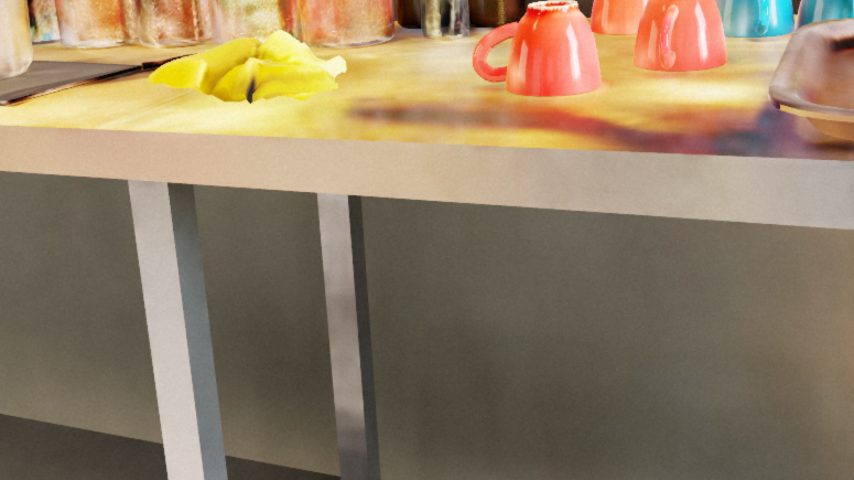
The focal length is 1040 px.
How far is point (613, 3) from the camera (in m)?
0.89
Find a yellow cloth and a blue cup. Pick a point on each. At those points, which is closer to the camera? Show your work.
Yellow cloth: pixel (256, 76), depth ≈ 71.0 cm
Blue cup: pixel (764, 4), depth ≈ 79.6 cm
Depths: 71.0 < 79.6
Closer: yellow cloth
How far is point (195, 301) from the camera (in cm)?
81.5
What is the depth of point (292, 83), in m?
0.70
